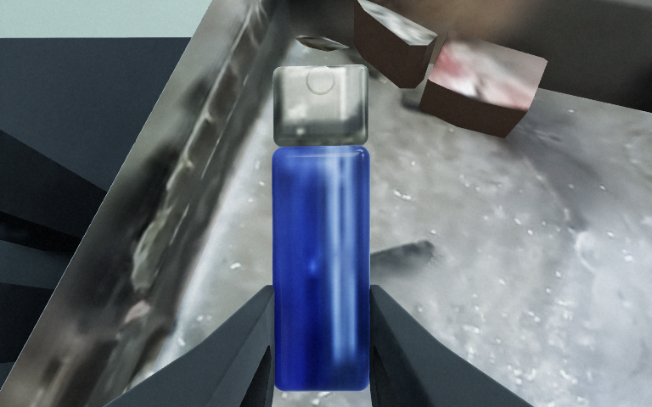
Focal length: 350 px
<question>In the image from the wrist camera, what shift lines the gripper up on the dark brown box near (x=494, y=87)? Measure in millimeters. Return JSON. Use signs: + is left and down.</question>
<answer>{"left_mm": -85, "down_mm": -42}</answer>
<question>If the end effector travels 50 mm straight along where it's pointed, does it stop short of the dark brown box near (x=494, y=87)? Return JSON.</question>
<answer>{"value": true}</answer>
